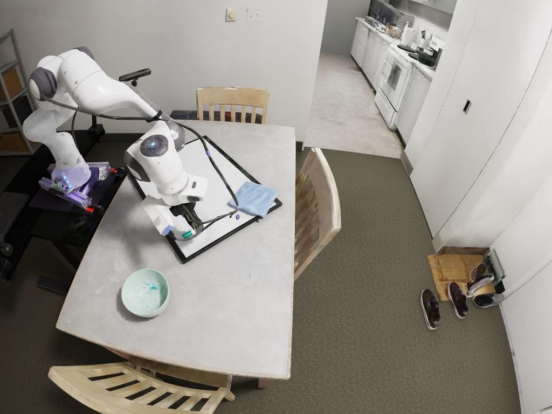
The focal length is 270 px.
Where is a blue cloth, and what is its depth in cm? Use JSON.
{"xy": [252, 203], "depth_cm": 99.4}
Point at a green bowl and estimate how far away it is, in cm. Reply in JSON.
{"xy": [136, 290], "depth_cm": 74.2}
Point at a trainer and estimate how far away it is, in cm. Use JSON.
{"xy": [460, 299], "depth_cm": 150.4}
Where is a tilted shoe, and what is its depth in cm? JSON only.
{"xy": [486, 279], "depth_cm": 156.3}
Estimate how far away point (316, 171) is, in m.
1.076
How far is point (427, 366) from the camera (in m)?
1.291
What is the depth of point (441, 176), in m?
1.887
